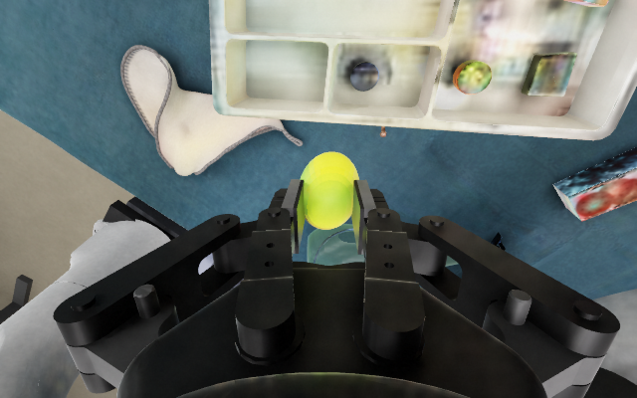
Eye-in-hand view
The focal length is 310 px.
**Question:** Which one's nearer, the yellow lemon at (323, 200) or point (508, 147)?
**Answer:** the yellow lemon at (323, 200)

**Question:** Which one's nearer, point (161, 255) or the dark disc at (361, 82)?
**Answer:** point (161, 255)

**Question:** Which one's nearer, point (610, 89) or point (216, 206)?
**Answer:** point (610, 89)

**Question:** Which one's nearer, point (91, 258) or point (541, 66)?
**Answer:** point (541, 66)

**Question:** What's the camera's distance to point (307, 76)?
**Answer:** 19.6 centimetres

